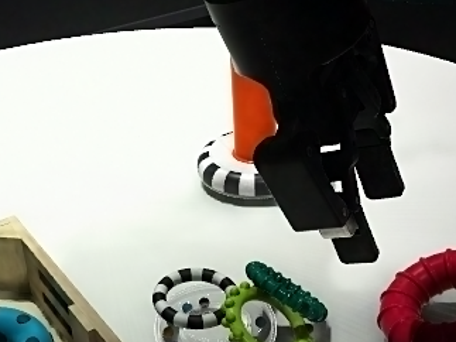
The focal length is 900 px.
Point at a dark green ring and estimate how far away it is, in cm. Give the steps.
Pixel: (290, 298)
Edge pixels: (247, 265), (325, 319)
Span in the image = √((325 - 247)² + (319 - 265)²) = 95 px
Real span ≈ 6.4 cm
Depth = focal length × real span / span in the image = 900 × 6.4 / 95 = 60.6 cm
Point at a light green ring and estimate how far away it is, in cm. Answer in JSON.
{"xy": [235, 305], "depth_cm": 59.5}
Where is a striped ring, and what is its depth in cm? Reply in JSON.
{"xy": [211, 322], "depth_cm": 60.1}
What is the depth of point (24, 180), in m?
0.86
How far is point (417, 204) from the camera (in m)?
0.75
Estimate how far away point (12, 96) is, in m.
1.05
